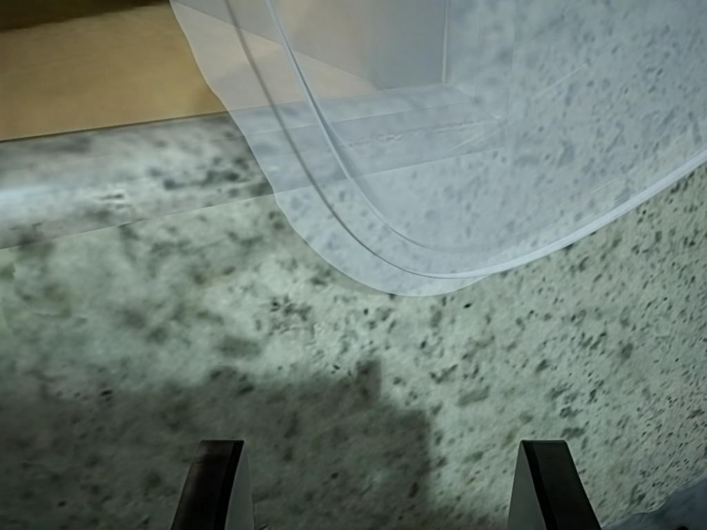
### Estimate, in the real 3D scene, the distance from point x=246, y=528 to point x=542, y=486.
about 4.6 cm

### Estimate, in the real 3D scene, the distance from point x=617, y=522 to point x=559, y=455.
about 31.1 cm

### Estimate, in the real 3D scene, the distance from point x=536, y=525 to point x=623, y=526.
about 32.0 cm

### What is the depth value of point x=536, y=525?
about 9.1 cm

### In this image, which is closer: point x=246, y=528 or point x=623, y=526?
point x=246, y=528

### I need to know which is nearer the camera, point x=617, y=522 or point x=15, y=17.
point x=617, y=522

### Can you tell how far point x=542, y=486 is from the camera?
about 9.2 cm

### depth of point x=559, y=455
about 9.8 cm

